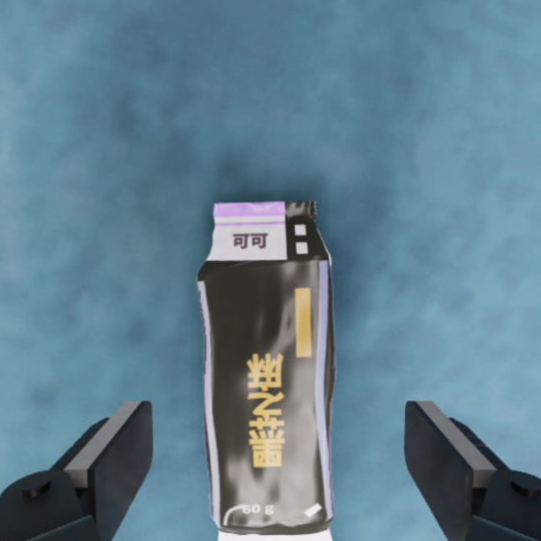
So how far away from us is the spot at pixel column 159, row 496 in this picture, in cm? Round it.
I'd say 19 centimeters.
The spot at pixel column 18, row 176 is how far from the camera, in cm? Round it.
Depth: 18 centimeters.
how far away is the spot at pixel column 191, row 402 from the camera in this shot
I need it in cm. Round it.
Its depth is about 19 centimeters.
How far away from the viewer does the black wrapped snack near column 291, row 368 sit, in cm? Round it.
Its depth is about 14 centimeters.
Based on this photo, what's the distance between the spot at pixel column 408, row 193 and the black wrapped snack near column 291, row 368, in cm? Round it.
That's roughly 10 centimeters.
